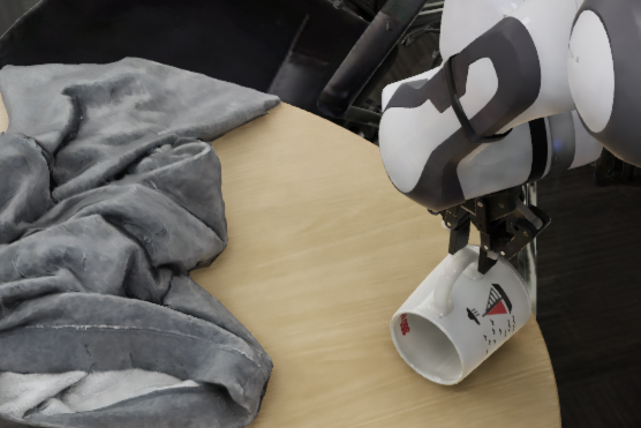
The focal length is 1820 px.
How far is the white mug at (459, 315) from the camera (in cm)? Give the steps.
Real span ~ 13.7 cm
Edges: (410, 365), (511, 264)
Span in the image = sqrt((511 - 410)**2 + (365 - 264)**2) = 143 px
Distance = focal length * real span / span in the image = 1820 * 13.7 / 143 = 174.4 cm
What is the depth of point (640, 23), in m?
0.96
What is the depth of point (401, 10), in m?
2.31
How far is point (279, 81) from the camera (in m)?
2.42
